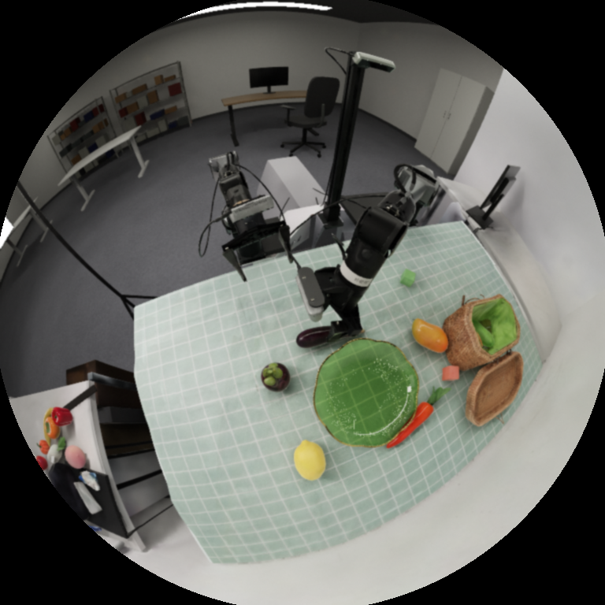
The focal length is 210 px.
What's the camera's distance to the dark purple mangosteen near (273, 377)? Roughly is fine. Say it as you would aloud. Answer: forty-one centimetres
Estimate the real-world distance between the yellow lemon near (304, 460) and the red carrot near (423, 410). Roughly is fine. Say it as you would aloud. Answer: twenty-nine centimetres
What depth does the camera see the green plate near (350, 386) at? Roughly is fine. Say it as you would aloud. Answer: forty-five centimetres
